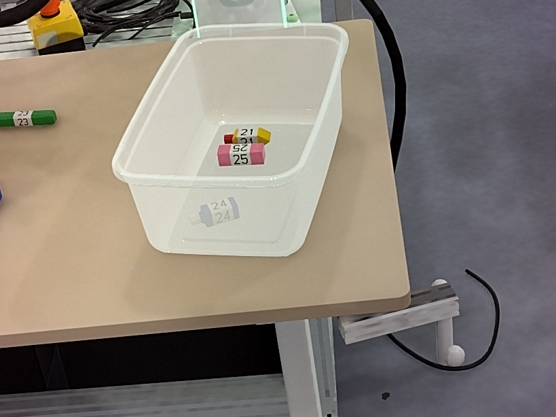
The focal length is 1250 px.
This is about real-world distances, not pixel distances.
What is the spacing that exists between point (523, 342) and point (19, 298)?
1.374m

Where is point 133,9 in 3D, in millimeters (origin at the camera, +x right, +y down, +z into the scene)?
(-251, -346, 2164)

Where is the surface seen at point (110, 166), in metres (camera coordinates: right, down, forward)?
(-0.203, -0.052, 1.516)

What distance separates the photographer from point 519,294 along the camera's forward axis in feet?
8.462

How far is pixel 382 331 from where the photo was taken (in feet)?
7.646

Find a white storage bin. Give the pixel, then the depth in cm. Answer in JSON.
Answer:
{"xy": [191, 119], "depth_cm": 151.0}

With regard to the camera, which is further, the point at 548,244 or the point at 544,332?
the point at 548,244

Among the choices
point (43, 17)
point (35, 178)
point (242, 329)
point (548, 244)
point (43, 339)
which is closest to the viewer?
point (43, 339)

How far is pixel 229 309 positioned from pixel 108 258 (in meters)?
0.173

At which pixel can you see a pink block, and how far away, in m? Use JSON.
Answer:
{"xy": [240, 153], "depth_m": 1.464}

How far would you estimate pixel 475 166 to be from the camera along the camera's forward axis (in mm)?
2965

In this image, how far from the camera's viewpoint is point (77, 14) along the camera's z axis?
212.1 cm

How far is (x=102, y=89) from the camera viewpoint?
1.670 metres

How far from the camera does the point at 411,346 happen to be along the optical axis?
2490 millimetres

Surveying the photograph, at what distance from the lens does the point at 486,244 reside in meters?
2.723

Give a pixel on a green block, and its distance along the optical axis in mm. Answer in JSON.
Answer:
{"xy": [11, 119], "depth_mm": 1609}

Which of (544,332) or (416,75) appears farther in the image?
(416,75)

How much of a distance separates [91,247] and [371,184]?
1.057 ft

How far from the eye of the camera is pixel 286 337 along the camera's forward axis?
164.2 centimetres

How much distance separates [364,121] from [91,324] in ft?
1.462
